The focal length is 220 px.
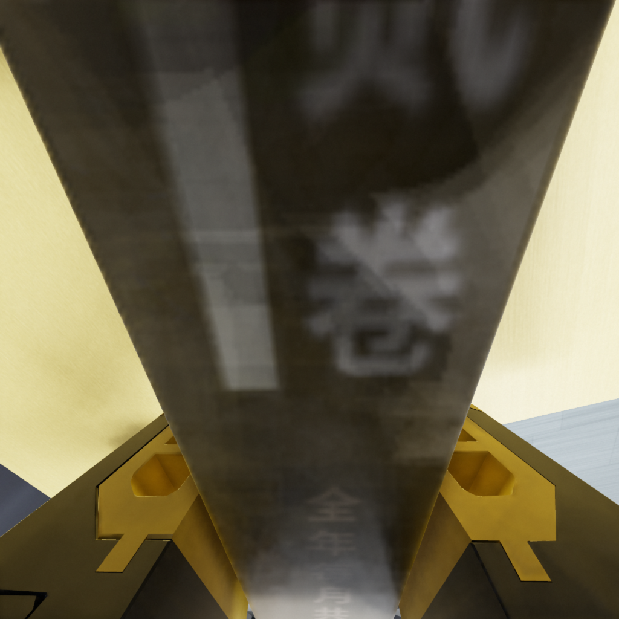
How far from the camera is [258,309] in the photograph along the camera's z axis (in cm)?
2.1

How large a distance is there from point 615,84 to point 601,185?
0.07 meters

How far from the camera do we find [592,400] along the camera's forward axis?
0.969 ft

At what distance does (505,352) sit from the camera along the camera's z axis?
0.26 metres

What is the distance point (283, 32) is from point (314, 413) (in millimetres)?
31

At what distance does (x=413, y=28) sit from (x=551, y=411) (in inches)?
18.09

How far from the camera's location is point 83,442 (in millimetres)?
329

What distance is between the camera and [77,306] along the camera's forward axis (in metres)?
0.24

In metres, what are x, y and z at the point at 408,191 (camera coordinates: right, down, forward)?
(0.007, -0.009, 0.016)

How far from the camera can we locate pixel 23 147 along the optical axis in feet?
0.60

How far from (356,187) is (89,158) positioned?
19 mm

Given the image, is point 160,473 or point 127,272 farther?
point 160,473

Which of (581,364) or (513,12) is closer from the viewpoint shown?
(513,12)

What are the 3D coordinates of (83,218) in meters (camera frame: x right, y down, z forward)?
(-0.018, -0.007, 0.018)

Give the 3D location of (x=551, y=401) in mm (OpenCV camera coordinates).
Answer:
(319, 122, 296)

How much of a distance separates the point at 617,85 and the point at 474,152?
0.31 meters

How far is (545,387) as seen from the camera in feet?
0.94

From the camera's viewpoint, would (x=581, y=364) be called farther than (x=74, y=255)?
Yes

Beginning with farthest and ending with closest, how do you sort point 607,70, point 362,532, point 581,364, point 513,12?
point 581,364
point 607,70
point 362,532
point 513,12

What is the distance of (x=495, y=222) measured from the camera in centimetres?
1.7

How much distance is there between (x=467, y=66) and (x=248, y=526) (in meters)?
0.06

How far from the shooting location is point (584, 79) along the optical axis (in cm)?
1.4

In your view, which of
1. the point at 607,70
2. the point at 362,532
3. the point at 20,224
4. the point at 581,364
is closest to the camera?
the point at 362,532
